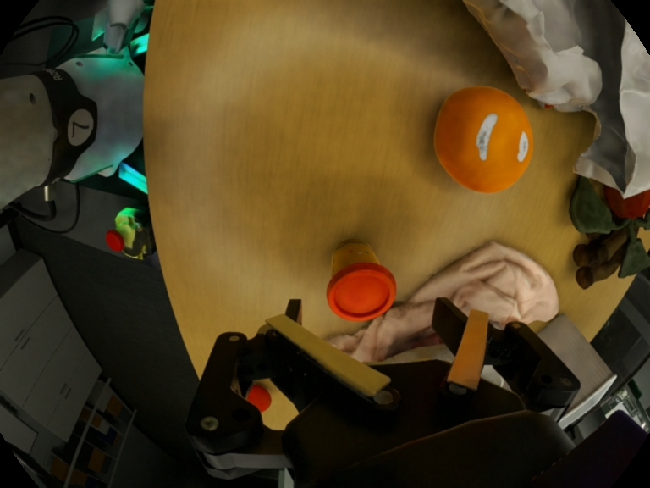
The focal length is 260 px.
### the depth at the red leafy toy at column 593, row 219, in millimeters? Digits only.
174

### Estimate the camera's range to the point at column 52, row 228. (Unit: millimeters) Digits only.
344

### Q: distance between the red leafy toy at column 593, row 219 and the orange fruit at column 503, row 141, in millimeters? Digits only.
196

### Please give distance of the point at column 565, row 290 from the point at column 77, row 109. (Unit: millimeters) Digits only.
638

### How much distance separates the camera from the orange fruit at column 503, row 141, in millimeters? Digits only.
126

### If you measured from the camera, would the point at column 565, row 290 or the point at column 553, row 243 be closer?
point at column 553, row 243

